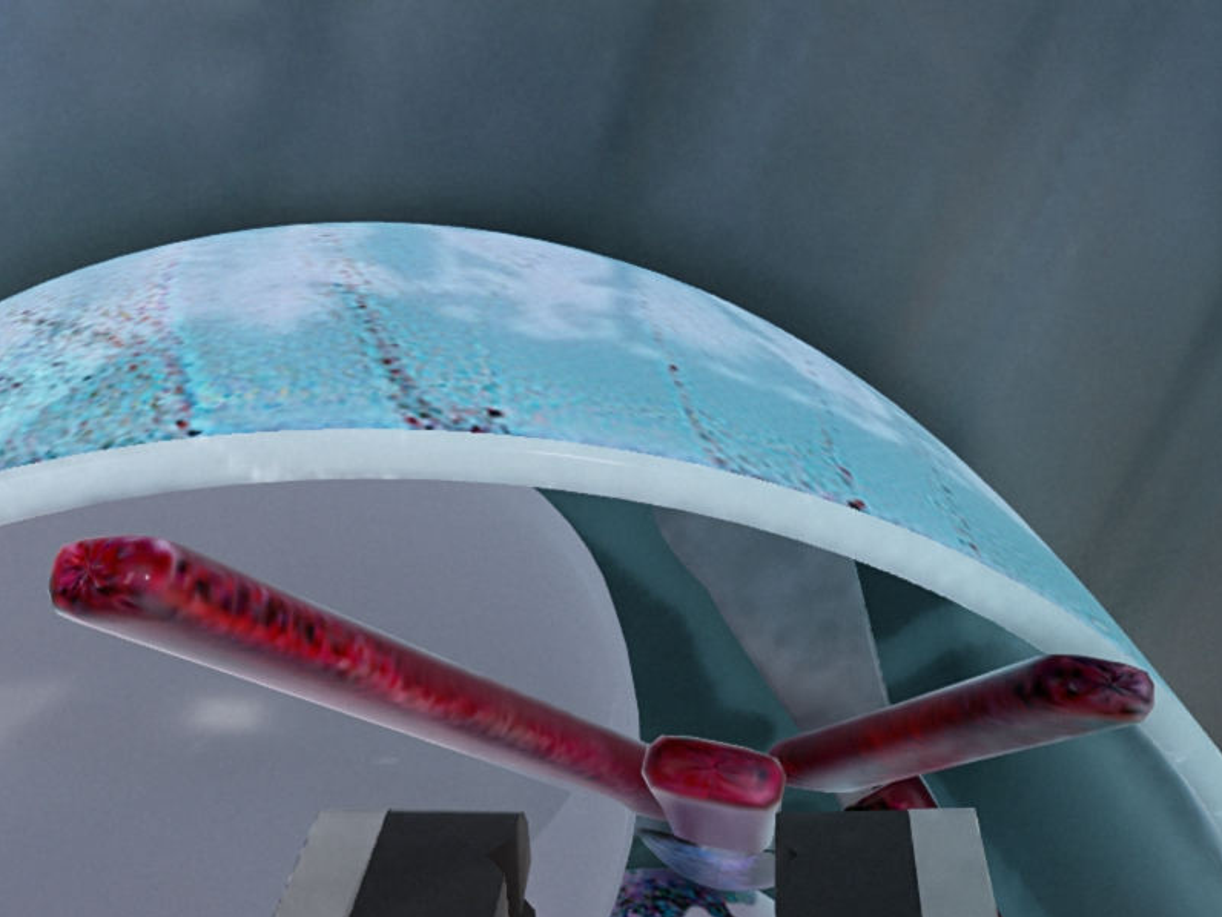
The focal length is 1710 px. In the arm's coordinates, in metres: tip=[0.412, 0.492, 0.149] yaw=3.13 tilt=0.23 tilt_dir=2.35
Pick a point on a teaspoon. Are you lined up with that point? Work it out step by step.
Teaspoon: pixel (728, 853)
Spot straight below the gripper: (567, 300)
Gap right in the picture ≈ 0.015 m
Gap up in the picture ≈ -0.067 m
Picture right, in the arm's axes = (cos(yaw), sin(yaw)) = (cos(3.13), sin(3.13)) = (-1.000, 0.012)
Picture up, in the arm's axes = (-sin(yaw), cos(yaw)) = (-0.012, -1.000)
Move = gap right × picture right + gap up × picture up = 0.015 × (-1.000, 0.012) + (-0.067) × (-0.012, -1.000) = (-0.014, 0.067) m
New position = tip + move = (0.412, 0.492) + (-0.014, 0.067) = (0.398, 0.559) m
Distance to move = √((-0.014)² + 0.067²) = 0.068 m
Lined up (within 0.02 m)? 0.068 ≥ 0.02, so no
